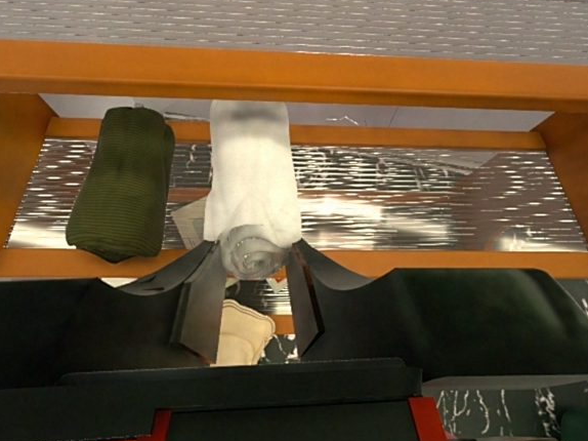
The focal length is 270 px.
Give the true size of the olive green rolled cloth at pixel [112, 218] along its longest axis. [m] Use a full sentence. The longest side of the olive green rolled cloth at pixel [112, 218] is approximately 0.108 m.
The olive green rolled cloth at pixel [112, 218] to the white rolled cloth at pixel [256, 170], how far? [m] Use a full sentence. In the real scene, the olive green rolled cloth at pixel [112, 218] and the white rolled cloth at pixel [256, 170] are separated by 0.093 m, point to point.
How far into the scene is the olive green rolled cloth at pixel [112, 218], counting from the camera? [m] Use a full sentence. The camera's distance to the olive green rolled cloth at pixel [112, 218] comes out to 0.152 m.
